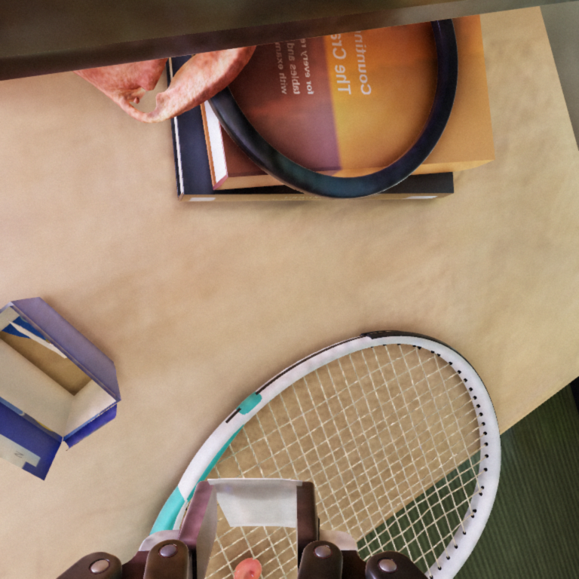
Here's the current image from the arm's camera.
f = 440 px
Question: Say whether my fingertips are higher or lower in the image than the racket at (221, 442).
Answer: Lower

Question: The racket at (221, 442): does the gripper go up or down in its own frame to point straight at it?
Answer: Down

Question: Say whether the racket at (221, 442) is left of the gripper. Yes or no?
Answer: Yes

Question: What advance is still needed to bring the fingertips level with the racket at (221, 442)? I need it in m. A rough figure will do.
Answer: 0.16 m

